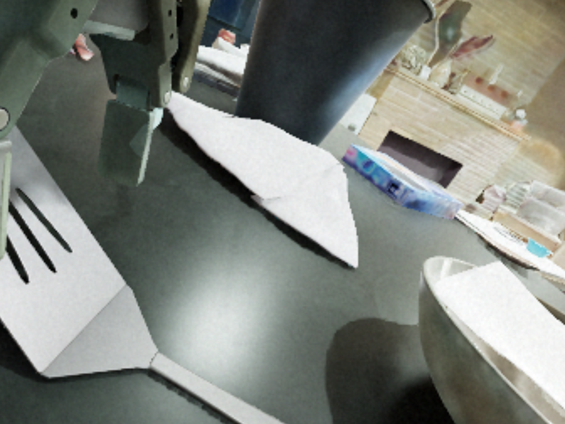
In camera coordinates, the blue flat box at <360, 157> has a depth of 65.3 cm.
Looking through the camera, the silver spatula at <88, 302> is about 14.2 cm away.
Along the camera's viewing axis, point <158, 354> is 14.5 cm out.
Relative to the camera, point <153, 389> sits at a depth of 13.6 cm.
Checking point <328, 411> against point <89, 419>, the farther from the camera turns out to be point <328, 411>.
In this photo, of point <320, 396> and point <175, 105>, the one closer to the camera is point <320, 396>.
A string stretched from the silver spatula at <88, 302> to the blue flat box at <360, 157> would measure 57.5 cm.
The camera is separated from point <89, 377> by 12.6 cm.
